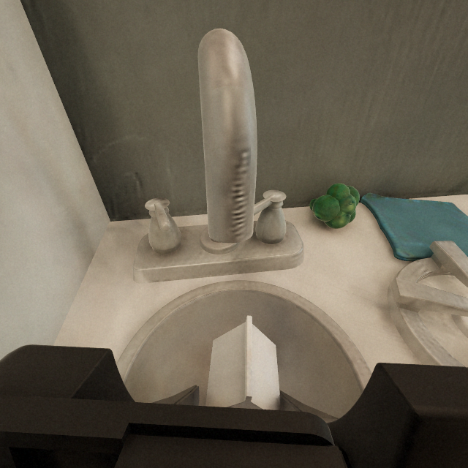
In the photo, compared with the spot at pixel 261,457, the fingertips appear higher.
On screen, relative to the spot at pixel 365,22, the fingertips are lower.
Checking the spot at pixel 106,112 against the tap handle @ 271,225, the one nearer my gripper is the tap handle @ 271,225.
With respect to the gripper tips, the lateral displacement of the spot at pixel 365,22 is 97 mm to the right.
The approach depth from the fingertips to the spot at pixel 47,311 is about 27 mm.
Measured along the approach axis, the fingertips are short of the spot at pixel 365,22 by 129 mm.
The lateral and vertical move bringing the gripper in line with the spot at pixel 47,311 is 126 mm to the left and 33 mm up.
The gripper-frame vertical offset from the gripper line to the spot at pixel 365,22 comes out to 232 mm up.
